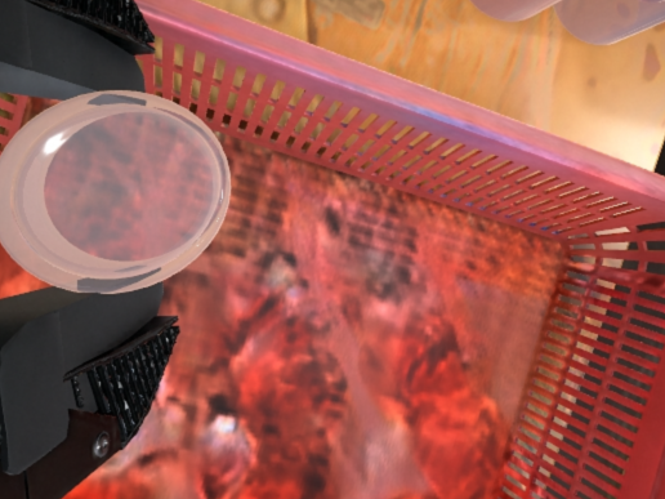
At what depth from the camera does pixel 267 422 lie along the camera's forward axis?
37.3 cm

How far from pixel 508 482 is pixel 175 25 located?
0.330 meters

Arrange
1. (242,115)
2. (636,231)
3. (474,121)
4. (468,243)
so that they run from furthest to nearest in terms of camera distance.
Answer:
(468,243), (636,231), (242,115), (474,121)

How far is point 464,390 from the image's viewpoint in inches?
15.74

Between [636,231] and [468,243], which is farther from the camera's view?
[468,243]

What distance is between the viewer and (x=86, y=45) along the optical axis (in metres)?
0.152

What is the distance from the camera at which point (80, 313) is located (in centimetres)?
14.2

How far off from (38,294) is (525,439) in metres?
0.329

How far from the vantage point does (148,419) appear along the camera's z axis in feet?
1.173

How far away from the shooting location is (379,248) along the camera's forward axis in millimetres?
378

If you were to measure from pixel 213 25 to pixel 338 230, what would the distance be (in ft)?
0.506

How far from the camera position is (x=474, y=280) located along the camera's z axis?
39.4 centimetres

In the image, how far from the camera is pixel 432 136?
29.1 cm

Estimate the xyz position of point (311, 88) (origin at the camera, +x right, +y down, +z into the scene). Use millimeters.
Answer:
(-9, -69, 271)

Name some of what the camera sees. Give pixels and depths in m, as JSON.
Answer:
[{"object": "red plastic basket", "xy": [343, 341], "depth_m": 0.379}, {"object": "translucent cup", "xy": [123, 226], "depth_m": 0.153}]

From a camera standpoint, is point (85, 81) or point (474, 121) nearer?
point (85, 81)

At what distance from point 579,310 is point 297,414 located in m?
0.183

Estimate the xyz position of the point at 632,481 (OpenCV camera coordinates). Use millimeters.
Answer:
(156, 121, 325)
